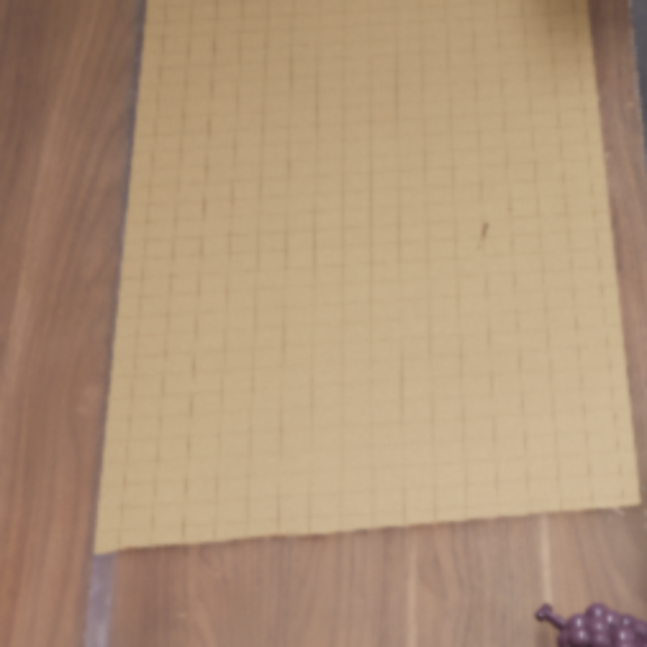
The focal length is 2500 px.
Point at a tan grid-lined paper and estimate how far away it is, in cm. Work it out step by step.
Location: (301, 168)
Opposite edges: (121, 277), (610, 233)
Size in the image = sqrt((610 - 121)^2 + (277 - 233)^2) = 491 px
True size ≈ 43.9 cm
Distance = focal length * true size / size in the image = 2500 * 43.9 / 491 = 223.5 cm
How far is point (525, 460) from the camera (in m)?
2.060
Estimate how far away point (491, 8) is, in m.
2.490
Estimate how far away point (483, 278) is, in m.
2.215
